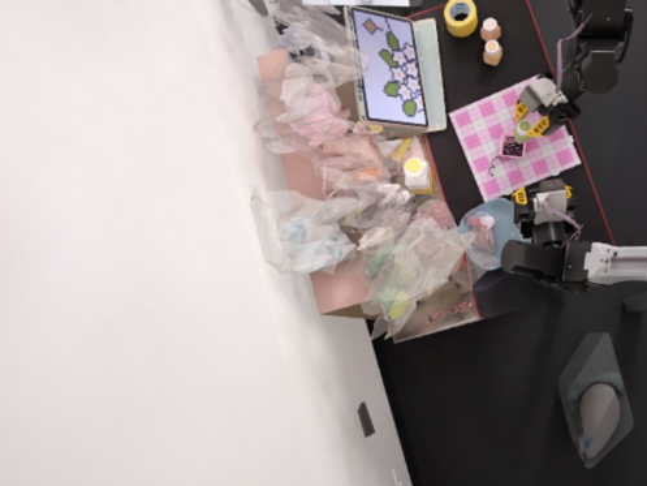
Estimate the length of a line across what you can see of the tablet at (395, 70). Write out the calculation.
Real span: about 25.4 cm
Endpoints: (389, 14), (402, 133)
Apparent span = sqrt((402 - 389)^2 + (133 - 14)^2) = 120 px
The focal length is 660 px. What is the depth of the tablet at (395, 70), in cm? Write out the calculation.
Distance from the camera = focal length * real span / apparent span = 660 * 25.4 / 120 = 139.7 cm
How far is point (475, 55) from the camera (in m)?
1.431
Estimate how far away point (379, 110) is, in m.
1.345
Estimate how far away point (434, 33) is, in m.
1.450
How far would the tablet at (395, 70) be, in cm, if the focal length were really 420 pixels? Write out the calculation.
Distance from the camera = focal length * real span / apparent span = 420 * 25.4 / 120 = 88.9 cm
